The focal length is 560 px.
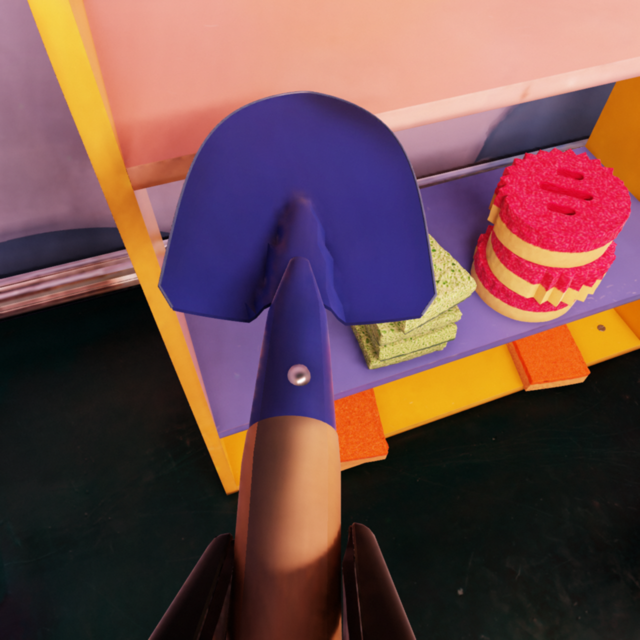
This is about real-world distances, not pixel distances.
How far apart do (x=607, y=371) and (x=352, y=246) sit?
0.59m

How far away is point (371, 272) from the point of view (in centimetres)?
14.1

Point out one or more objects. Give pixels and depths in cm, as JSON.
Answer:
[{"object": "blue shovel", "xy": [269, 215], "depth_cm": 15.3}, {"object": "round sponge", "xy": [575, 225], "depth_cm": 41.9}]

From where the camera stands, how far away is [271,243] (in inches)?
5.78

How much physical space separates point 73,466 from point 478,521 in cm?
41.2

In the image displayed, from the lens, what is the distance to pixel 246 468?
10.0 cm

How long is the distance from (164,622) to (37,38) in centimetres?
51.1

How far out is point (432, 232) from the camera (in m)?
0.57

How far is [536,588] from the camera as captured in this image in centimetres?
51.2

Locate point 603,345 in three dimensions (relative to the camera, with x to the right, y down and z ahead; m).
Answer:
(0.327, 0.030, 0.645)

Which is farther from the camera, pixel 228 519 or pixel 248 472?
pixel 228 519

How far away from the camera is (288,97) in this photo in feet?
0.61

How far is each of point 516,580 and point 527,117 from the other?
21.09 inches

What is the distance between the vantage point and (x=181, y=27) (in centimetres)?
28.9

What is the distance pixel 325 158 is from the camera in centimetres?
16.8

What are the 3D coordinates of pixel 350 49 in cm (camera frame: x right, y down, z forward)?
(1.5, -13.5, 27.9)

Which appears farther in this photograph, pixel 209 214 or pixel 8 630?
pixel 8 630

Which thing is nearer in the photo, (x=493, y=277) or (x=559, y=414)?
(x=493, y=277)
